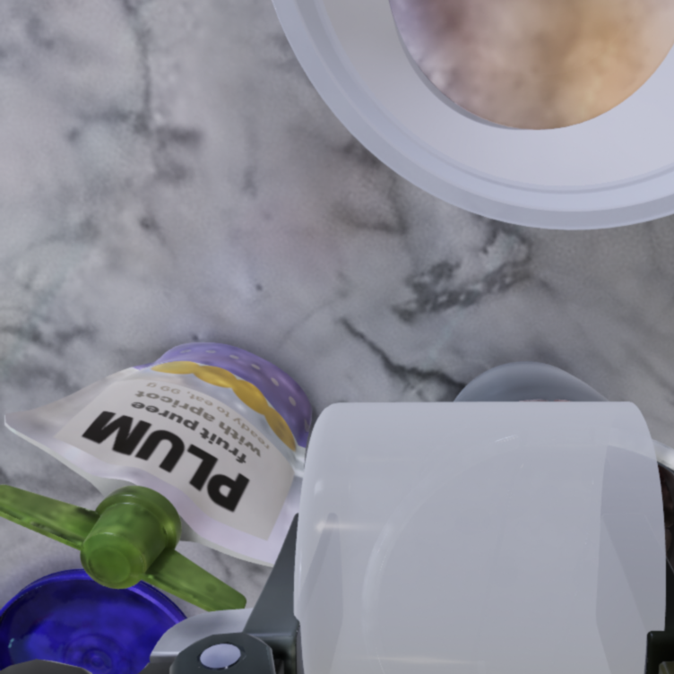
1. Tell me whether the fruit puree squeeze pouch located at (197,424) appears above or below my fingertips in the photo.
Above.
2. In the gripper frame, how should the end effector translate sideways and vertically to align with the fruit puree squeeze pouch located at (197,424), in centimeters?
7.8 centimeters to the left, then 1.0 centimeters down.
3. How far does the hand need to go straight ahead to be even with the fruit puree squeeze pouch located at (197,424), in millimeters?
98 millimeters.
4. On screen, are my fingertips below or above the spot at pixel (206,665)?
Above.
